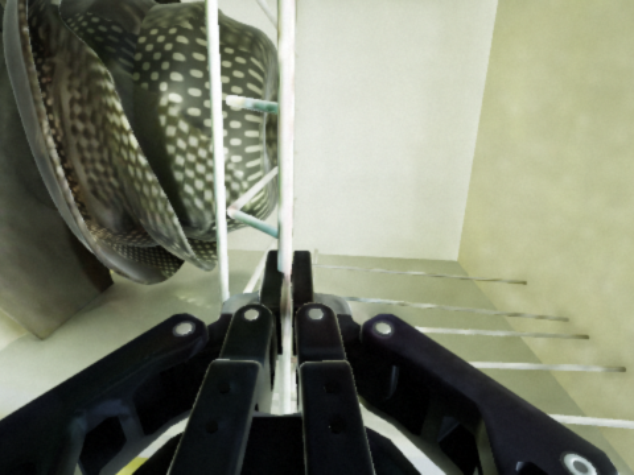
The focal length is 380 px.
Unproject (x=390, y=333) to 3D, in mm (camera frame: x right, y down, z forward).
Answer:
(19, 26, 101)

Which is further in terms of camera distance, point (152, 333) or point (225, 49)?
point (225, 49)

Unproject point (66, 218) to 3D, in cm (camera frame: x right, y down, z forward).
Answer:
(-15.0, -1.1, 21.9)

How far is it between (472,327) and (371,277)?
12.4cm

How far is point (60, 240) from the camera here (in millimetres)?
300

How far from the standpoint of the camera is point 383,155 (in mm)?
452

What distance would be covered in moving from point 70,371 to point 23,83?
0.18 m

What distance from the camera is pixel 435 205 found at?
0.47m

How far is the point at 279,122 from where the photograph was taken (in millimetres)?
115

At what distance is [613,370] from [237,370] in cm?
21.6

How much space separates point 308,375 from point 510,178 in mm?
334

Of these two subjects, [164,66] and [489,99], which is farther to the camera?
[489,99]

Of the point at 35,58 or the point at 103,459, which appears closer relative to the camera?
the point at 103,459

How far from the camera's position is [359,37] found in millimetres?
416

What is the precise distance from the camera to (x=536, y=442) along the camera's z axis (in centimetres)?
7.4

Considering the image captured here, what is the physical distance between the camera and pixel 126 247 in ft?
1.02

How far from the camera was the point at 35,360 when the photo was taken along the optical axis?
0.26 metres
